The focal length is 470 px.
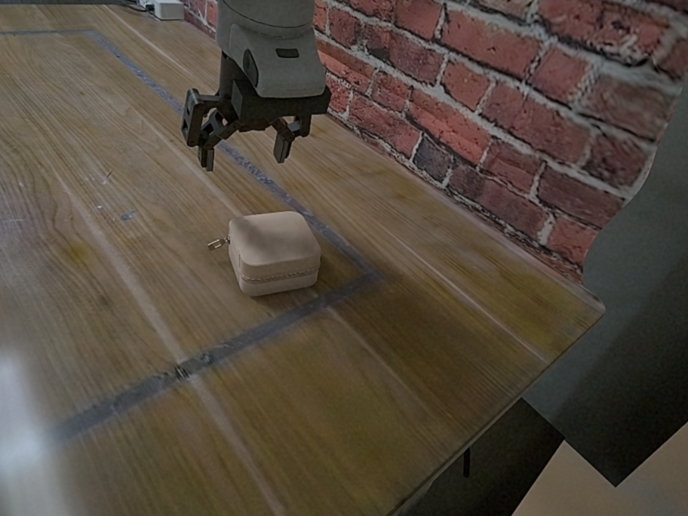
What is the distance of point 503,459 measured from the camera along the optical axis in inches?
55.12

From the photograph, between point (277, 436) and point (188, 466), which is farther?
point (277, 436)

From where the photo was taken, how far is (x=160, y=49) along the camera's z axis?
1139mm

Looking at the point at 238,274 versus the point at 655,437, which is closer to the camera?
the point at 238,274

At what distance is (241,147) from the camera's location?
83.6cm

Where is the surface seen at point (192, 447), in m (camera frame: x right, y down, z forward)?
(-0.132, 0.166, 0.420)

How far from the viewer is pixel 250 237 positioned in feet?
1.859

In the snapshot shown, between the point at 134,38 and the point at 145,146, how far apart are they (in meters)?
0.559

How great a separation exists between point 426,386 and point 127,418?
29.2cm

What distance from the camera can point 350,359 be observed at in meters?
0.516

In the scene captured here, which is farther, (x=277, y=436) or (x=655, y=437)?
(x=655, y=437)

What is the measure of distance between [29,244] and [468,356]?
54.2cm

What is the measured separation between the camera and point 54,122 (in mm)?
802

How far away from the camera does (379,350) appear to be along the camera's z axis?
53.2 centimetres

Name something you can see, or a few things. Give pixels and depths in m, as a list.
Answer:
- white power strip [167, 10]: 1.299 m
- pink jewelry box [266, 253]: 0.549 m

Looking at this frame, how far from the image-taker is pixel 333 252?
0.652 m

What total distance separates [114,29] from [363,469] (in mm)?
1245

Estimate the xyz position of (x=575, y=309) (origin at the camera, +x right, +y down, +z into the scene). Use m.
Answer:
(0.322, 0.072, 0.636)
